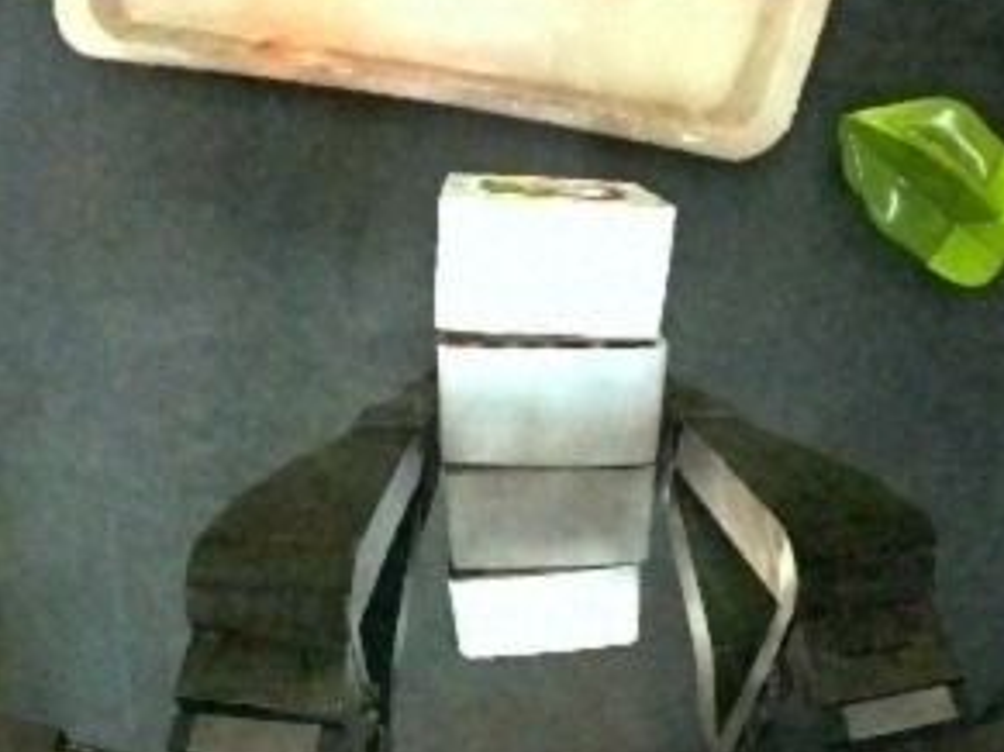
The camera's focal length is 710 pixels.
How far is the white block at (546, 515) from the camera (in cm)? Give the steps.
Physical size ≈ 3.6 cm
Opposite edges: (448, 515), (652, 515)
Size in the image = 652 - 448 = 204 px
Distance from the camera = focal length * physical size / size in the image = 710 * 3.6 / 204 = 12.5 cm
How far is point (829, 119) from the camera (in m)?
0.193
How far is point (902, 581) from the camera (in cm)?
7.2
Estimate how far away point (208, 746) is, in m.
0.061
